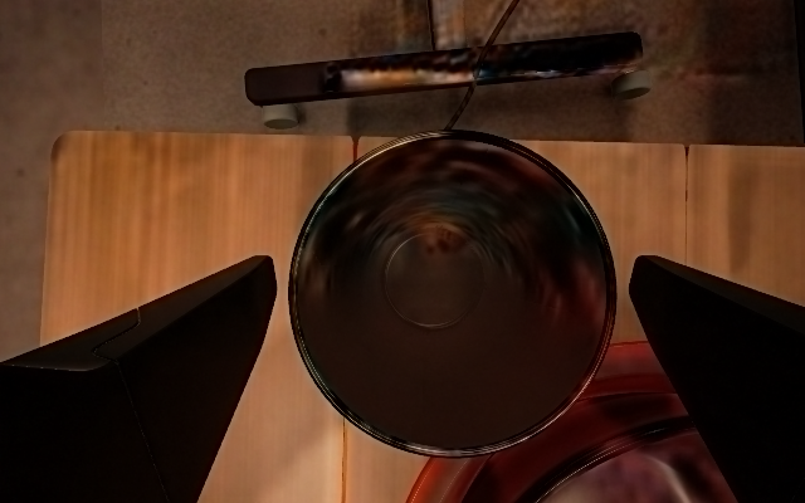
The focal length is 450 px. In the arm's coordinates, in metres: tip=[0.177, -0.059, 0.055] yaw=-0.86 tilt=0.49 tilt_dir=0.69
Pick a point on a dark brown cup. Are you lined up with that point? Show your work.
Dark brown cup: at (484, 286)
Where the gripper would land: (433, 271)
Offset right in the picture ≈ 0.022 m
Offset up in the picture ≈ -0.006 m
Picture right, in the arm's axes = (cos(yaw), sin(yaw)) = (cos(-0.86), sin(-0.86)) = (0.652, -0.758)
Picture up, in the arm's axes = (-sin(yaw), cos(yaw)) = (0.758, 0.652)
Move = offset right × picture right + offset up × picture up = 0.022 × (0.652, -0.758) + (-0.006) × (0.758, 0.652) = (0.010, -0.021) m
Goal = tip + move = (0.177, -0.059) + (0.010, -0.021) = (0.187, -0.080) m
Distance to move = √(0.010² + (-0.021)²) = 0.023 m
Lined up (within 0.02 m)? 0.023 ≥ 0.02, so no
